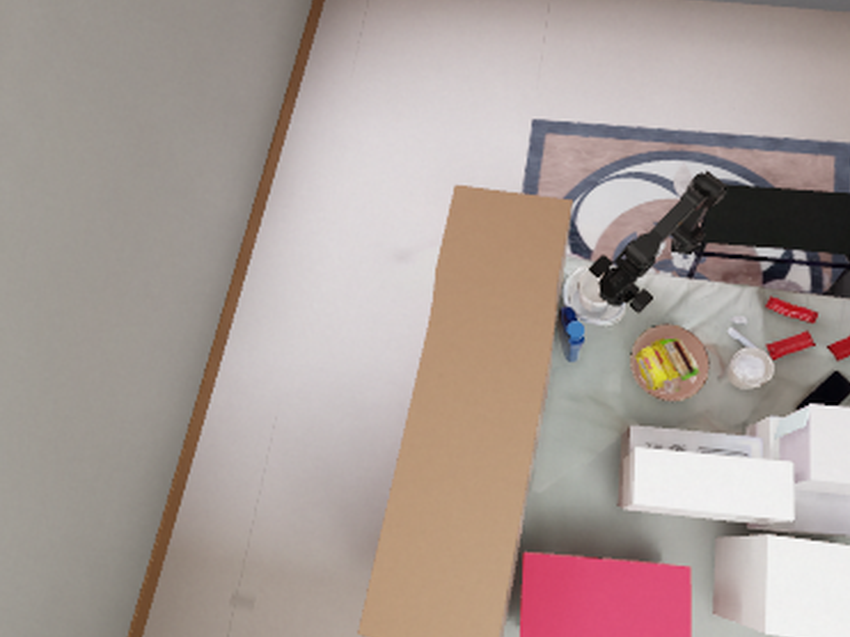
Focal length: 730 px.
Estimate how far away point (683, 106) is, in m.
2.91
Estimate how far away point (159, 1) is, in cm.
211.8
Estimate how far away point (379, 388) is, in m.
2.75
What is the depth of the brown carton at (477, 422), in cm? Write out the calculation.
Real span ≈ 31.1 cm
Edge pixels: (408, 407), (540, 436)
Apparent span = sqrt((540 - 408)^2 + (436 - 407)^2) = 135 px
Depth = focal length * real span / apparent span = 730 * 31.1 / 135 = 168.2 cm
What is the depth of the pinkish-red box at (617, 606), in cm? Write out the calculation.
Real span ≈ 37.5 cm
Edge pixels: (522, 599), (691, 613)
Apparent span = sqrt((691 - 522)^2 + (613 - 599)^2) = 170 px
Depth = focal length * real span / apparent span = 730 * 37.5 / 170 = 161.0 cm
